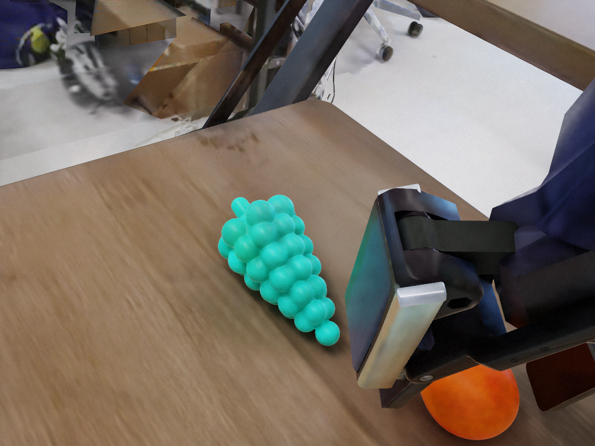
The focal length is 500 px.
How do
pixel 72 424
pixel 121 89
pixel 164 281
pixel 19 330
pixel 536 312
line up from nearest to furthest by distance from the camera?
pixel 536 312
pixel 72 424
pixel 19 330
pixel 164 281
pixel 121 89

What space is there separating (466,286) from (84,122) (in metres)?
1.587

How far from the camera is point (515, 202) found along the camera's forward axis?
0.395 feet

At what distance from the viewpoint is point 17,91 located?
157.4 cm

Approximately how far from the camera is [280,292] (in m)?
0.226

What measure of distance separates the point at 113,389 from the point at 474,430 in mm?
144

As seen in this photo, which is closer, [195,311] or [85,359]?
[85,359]

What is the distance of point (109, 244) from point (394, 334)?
180 mm

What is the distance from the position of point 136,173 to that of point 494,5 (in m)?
0.209

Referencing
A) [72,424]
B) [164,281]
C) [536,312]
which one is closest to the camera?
[536,312]

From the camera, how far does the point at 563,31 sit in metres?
0.209

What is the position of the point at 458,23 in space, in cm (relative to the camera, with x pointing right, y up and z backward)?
(7.6, 9.4, -23.5)

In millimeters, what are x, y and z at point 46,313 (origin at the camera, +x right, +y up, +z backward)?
(-110, -40, -219)

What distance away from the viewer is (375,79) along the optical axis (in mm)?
2024

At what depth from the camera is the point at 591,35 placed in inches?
8.30

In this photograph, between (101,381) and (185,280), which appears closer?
(101,381)

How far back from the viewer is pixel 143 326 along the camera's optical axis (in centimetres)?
22.2

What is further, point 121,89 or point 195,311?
point 121,89

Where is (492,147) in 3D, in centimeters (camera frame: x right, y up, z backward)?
(69.3, 26.8, -177.2)

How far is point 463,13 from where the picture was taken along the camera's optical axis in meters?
0.232

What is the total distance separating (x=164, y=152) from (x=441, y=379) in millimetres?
212

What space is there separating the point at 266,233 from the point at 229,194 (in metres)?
0.082

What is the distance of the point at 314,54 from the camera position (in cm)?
38.2
